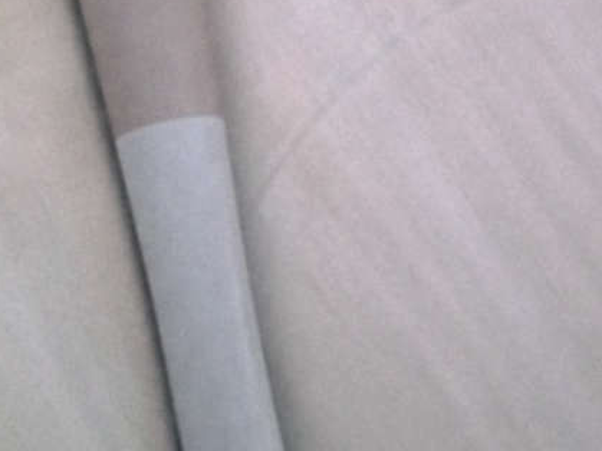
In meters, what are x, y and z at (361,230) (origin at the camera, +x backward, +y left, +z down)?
(-0.181, -0.009, 0.001)

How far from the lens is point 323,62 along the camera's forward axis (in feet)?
0.607

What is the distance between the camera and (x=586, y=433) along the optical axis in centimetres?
17.8

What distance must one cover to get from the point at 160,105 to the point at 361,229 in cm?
3.5

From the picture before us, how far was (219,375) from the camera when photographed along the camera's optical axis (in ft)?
0.537

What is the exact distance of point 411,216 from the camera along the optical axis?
182 millimetres

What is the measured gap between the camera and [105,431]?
0.174 metres

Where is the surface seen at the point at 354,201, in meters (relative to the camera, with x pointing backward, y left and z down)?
(-0.182, -0.008, -0.003)

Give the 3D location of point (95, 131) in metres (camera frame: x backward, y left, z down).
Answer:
(-0.181, 0.030, -0.014)

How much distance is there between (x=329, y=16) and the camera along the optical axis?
0.186m

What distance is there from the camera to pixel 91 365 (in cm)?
17.5

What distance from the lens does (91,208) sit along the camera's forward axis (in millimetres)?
179

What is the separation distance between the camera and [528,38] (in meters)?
0.188

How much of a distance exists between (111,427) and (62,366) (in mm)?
11
